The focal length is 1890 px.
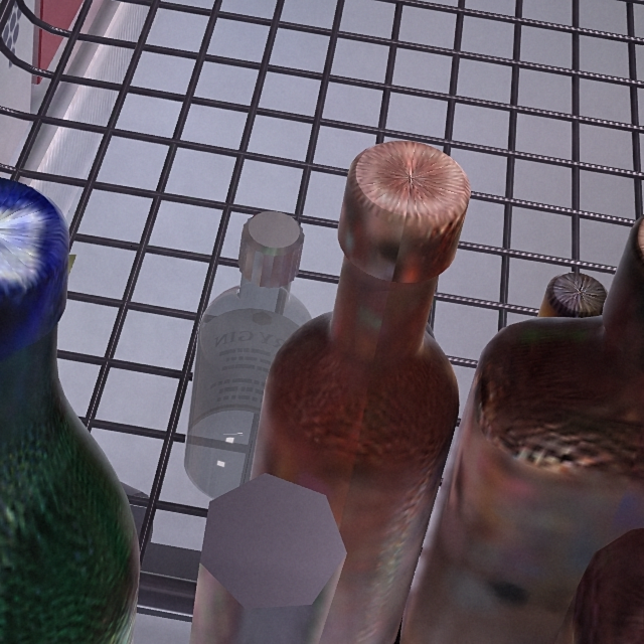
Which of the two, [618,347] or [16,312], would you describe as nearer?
[16,312]

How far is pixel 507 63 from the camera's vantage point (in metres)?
0.710

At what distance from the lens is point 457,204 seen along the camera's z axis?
403 mm

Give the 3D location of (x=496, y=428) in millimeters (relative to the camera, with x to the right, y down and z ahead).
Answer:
(40, 24, 435)

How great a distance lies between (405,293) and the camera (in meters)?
0.418

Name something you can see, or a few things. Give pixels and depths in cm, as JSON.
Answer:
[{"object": "grey wire shopping cart", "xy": [264, 562], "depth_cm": 3.9}]

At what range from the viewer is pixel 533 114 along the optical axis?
27.30 inches

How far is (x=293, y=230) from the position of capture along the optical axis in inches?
19.28

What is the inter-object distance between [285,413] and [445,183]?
2.91 inches

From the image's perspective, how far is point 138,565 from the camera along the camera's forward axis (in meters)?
0.401

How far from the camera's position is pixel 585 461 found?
0.431 m

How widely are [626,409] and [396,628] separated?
12.2 cm

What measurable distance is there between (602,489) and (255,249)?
112 mm

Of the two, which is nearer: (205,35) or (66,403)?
(66,403)

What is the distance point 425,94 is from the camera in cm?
69.3

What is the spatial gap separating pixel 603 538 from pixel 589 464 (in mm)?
27

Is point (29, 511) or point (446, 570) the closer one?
point (29, 511)

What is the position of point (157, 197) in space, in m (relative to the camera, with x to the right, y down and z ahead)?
(-0.056, -0.042, 0.639)
